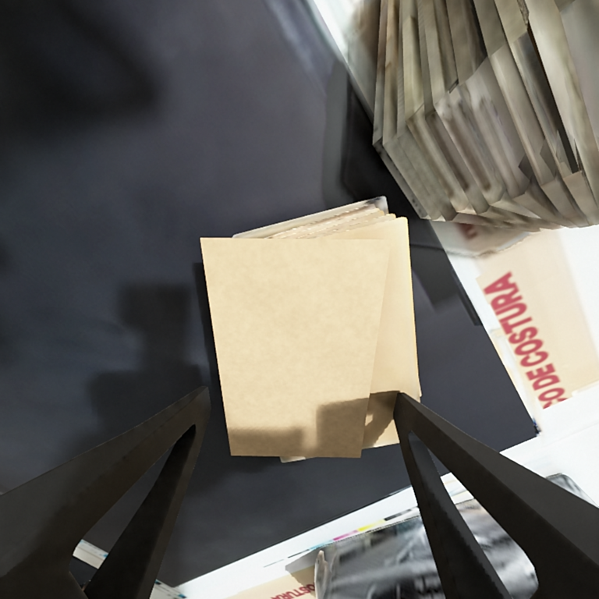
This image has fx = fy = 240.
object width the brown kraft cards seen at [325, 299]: 0.063 m
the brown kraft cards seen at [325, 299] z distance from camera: 0.086 m
